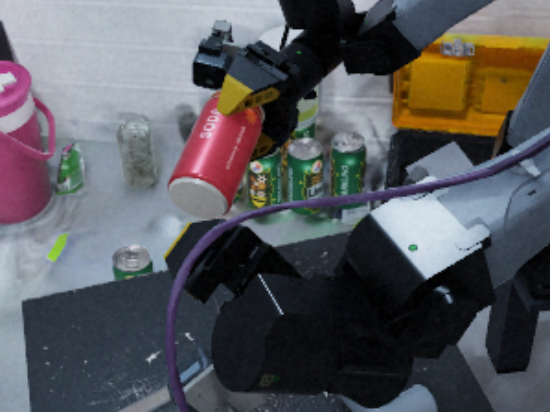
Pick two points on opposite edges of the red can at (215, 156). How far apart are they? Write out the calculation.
Physical size ≈ 11.3 cm
Edge pixels: (191, 214), (234, 114)
Size in the image = √((234 − 191)² + (214 − 114)²) = 109 px
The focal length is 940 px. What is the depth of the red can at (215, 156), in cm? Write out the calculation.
Depth = focal length × physical size ÷ size in the image = 940 × 11.3 ÷ 109 = 97.4 cm
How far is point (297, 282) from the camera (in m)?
0.585
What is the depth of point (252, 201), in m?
1.512
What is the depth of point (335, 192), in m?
1.495
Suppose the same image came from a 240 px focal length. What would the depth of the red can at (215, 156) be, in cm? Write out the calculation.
Depth = focal length × physical size ÷ size in the image = 240 × 11.3 ÷ 109 = 24.9 cm
